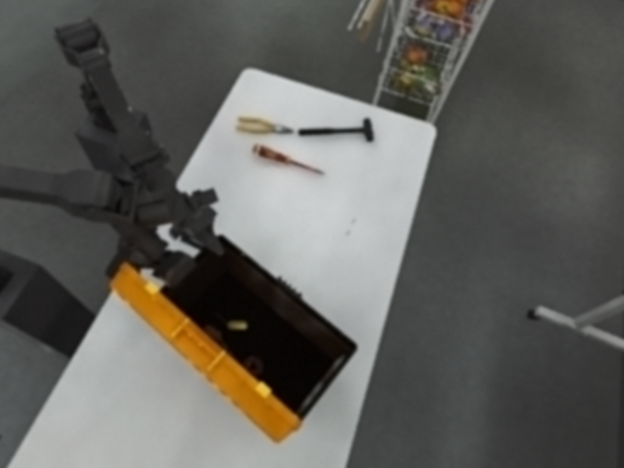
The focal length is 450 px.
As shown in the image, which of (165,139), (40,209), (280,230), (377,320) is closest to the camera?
(377,320)

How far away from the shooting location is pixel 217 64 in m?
2.379

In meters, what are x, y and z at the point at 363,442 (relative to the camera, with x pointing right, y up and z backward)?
(0.182, -0.738, -1.589)

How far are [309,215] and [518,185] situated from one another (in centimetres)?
145.5

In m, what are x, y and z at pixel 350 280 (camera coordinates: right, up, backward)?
(0.090, -0.110, -1.057)

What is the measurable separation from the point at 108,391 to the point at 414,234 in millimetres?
1444

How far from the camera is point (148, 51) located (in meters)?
2.382

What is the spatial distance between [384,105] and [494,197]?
0.721 meters

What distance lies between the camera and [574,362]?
1.800m

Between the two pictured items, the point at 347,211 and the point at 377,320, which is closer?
the point at 377,320

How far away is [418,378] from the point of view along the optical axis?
5.615ft

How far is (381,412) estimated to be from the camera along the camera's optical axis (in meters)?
1.641

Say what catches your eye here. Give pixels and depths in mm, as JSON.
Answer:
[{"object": "toolbox", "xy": [280, 332], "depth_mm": 978}, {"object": "black hammer", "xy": [368, 132], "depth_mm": 1242}]

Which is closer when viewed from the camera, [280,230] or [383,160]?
[280,230]

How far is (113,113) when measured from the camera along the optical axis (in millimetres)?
820

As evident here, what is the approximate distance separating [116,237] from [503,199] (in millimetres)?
1758

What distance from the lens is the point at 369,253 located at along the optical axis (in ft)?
3.591

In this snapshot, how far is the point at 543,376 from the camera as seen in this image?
5.776ft
